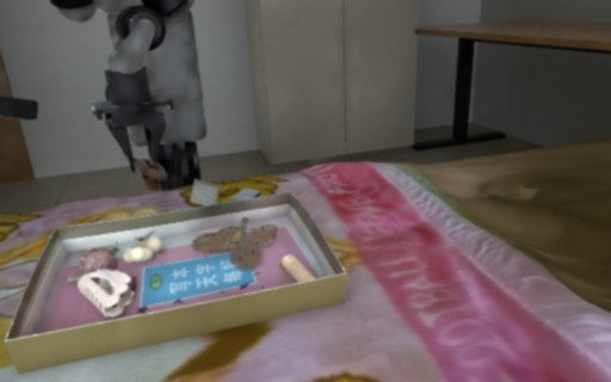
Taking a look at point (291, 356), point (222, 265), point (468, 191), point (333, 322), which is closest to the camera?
point (291, 356)

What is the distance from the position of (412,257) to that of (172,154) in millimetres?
796

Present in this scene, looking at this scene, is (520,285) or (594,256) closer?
(520,285)

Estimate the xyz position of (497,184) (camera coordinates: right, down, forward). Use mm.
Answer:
(326, -11, 812)

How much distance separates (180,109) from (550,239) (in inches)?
30.13

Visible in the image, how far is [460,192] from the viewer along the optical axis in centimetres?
79.5

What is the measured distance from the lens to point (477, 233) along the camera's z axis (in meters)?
0.604

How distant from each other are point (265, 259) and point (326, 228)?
0.116 meters

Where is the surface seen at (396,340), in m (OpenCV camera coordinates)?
(0.084, 0.138, 0.439)

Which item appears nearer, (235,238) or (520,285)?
(520,285)

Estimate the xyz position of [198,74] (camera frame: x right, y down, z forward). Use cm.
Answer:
(-23.2, -25.3, 103.8)

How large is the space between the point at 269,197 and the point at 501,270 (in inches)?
12.56

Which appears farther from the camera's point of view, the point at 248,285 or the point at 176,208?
the point at 176,208

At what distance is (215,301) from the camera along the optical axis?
0.447m

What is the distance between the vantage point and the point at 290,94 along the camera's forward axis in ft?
8.617

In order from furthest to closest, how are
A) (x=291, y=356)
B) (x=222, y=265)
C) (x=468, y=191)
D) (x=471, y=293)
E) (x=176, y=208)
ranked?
(x=468, y=191), (x=176, y=208), (x=222, y=265), (x=471, y=293), (x=291, y=356)

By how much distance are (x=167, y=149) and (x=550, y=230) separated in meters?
0.888

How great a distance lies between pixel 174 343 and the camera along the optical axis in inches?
17.82

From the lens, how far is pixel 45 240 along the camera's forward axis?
66.8cm

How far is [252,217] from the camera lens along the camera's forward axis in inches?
26.96

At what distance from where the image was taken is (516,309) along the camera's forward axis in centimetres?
47.1

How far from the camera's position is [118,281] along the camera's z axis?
505mm

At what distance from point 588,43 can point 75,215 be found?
65.71 inches
